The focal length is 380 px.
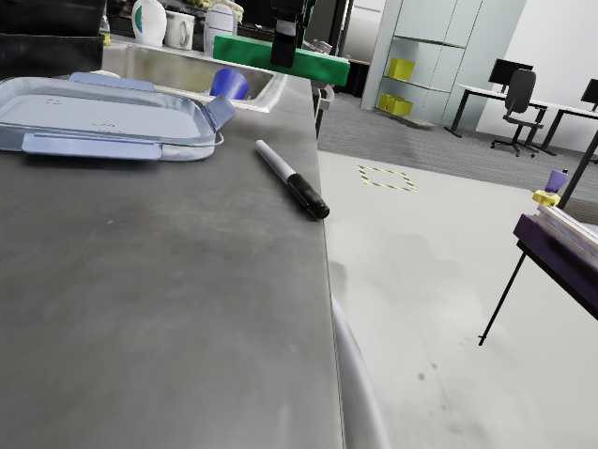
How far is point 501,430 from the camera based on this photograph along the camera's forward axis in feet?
3.844

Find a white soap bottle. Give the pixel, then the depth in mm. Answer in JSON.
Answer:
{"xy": [148, 12], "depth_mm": 939}

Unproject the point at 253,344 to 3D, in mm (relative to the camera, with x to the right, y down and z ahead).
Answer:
(-16, 42, 132)

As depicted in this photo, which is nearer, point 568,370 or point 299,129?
point 299,129

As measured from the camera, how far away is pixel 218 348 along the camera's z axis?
12.7cm

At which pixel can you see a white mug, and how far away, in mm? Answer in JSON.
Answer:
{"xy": [182, 34], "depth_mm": 1050}

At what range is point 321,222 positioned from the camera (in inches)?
9.06

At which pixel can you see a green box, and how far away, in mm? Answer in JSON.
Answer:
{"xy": [254, 48], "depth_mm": 350}

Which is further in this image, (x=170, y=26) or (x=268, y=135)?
(x=170, y=26)

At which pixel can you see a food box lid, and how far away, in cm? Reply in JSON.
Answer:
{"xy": [173, 132], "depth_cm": 32.8}

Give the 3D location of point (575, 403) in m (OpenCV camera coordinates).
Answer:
(0.974, 0.629, 1.332)

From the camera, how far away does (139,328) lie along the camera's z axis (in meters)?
0.129

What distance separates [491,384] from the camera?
4.390 feet

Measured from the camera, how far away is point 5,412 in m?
0.096

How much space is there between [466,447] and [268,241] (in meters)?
1.210

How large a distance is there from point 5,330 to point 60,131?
162 millimetres

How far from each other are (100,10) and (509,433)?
1449 mm

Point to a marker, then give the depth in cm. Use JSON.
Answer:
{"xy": [269, 156], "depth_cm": 29.8}

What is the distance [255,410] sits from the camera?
4.30 inches

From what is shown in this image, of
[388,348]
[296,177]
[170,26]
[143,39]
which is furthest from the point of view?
[388,348]

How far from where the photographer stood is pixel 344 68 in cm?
35.0

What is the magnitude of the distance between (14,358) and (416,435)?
4.011 ft
